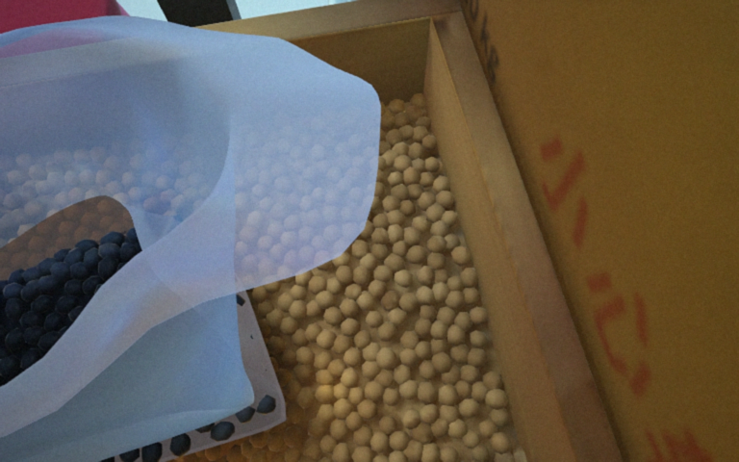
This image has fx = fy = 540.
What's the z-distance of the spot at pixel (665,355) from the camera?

I'd estimate 13.3 cm.

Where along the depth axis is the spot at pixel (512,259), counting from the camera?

The camera is 18.8 cm from the spot at pixel (512,259).

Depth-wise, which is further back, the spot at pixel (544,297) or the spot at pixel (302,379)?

The spot at pixel (302,379) sits farther back.

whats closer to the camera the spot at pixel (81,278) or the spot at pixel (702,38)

The spot at pixel (702,38) sits closer.

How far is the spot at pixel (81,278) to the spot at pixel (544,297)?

Close to 18.1 cm.

